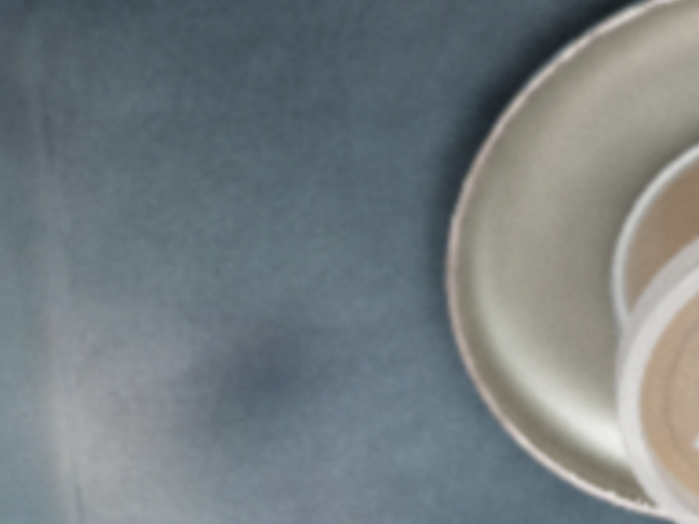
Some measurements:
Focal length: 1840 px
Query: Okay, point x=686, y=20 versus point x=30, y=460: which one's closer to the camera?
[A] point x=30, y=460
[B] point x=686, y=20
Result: B
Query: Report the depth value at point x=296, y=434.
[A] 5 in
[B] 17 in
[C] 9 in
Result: B
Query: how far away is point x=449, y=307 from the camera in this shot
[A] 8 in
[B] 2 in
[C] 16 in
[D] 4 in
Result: C
